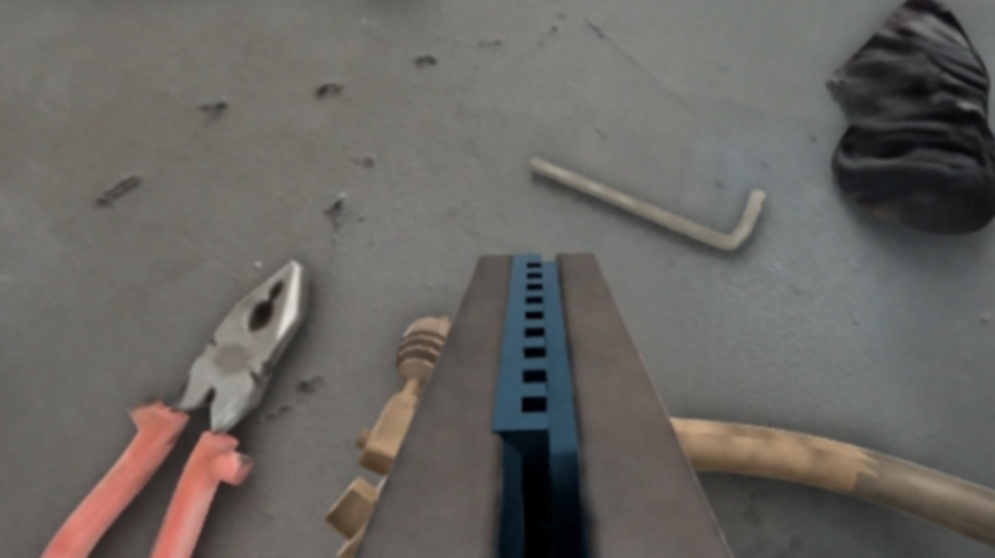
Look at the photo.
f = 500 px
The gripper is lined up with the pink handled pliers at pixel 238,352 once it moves 13.6 cm left and 7.9 cm down.
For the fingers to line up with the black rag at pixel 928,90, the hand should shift 18.9 cm right.
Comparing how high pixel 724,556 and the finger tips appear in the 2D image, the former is lower.
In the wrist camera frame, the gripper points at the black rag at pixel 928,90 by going up.
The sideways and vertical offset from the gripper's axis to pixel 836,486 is 12.4 cm right and 12.3 cm down.
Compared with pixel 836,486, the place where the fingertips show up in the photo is higher.
